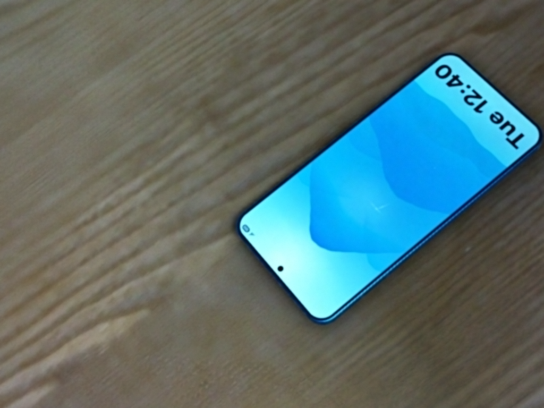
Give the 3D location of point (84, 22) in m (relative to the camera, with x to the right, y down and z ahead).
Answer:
(-0.118, -0.115, 0.499)

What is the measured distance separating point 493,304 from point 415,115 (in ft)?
0.36

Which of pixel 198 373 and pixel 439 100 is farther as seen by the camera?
pixel 439 100

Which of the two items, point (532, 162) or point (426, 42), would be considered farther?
point (426, 42)

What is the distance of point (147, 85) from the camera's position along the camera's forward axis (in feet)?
1.55

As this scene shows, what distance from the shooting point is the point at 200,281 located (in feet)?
1.38

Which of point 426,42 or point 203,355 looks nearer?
point 203,355

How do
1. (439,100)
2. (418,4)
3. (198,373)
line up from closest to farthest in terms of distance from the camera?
(198,373) → (439,100) → (418,4)

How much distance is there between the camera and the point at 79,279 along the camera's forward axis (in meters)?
0.43

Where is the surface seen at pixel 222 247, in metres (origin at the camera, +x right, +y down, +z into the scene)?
(-0.027, 0.024, 0.427)

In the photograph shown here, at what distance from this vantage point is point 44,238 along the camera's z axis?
44.5cm

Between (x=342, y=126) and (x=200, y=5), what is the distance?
0.12 m

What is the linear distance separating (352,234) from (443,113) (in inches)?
3.30

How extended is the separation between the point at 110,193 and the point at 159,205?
1.21 inches

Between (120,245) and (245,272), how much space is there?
0.07 m

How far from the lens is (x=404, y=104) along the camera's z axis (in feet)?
1.42

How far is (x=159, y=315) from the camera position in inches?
16.44

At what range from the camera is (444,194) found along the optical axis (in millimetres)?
410

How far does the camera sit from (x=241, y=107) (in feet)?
1.50

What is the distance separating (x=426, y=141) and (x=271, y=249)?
0.10 m

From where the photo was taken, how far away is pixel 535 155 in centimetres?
41.9

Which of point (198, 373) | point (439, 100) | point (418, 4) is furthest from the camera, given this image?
point (418, 4)

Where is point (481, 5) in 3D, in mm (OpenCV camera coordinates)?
(122, -115, 459)
